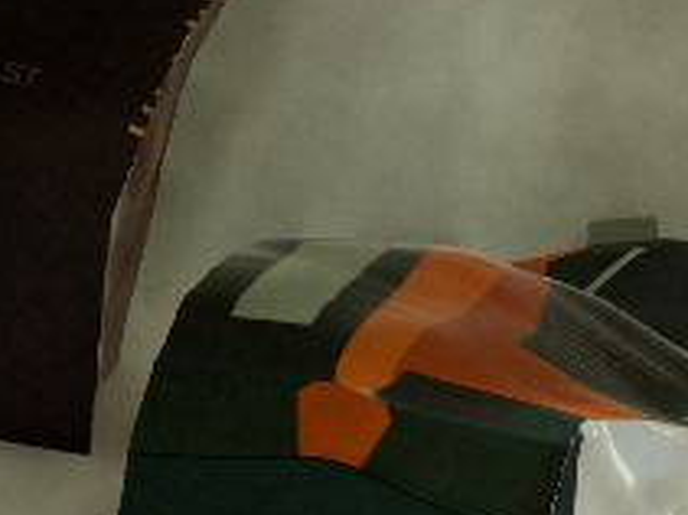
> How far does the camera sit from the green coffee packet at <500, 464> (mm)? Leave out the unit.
898
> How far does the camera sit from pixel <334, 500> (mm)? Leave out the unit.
907
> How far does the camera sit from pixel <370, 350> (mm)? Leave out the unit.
907
